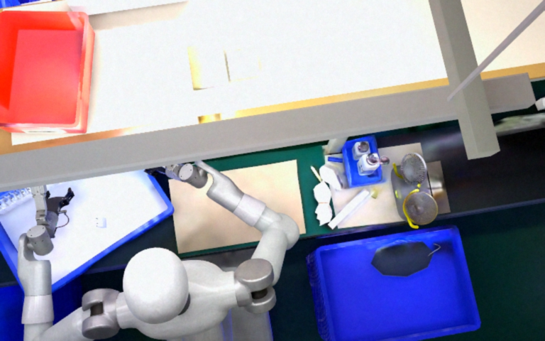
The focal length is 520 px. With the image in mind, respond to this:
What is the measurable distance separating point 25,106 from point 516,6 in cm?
158.5

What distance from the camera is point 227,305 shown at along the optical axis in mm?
1461

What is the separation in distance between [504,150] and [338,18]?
0.904 meters

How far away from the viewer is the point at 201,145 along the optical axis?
78.6 cm

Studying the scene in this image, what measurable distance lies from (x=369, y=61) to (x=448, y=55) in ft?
2.929

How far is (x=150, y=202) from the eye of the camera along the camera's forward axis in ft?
6.579

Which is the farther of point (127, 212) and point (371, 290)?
point (371, 290)

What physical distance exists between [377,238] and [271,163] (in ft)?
1.754

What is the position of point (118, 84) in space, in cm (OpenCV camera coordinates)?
(-47.9, -26.6, 162.6)

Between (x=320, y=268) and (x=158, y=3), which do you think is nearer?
(x=158, y=3)

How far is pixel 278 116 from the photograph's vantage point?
31.36 inches

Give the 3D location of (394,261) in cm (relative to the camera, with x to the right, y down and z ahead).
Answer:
(49.8, 36.8, 213.1)

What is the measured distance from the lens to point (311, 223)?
1.998 meters

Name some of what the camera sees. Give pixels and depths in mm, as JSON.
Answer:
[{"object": "white dispenser bottle", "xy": [362, 165], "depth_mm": 1935}]

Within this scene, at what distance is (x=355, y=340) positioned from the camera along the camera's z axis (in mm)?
2129

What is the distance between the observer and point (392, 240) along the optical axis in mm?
2213

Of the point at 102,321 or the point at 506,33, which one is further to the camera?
the point at 506,33

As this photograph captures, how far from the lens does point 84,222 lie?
1.987 meters
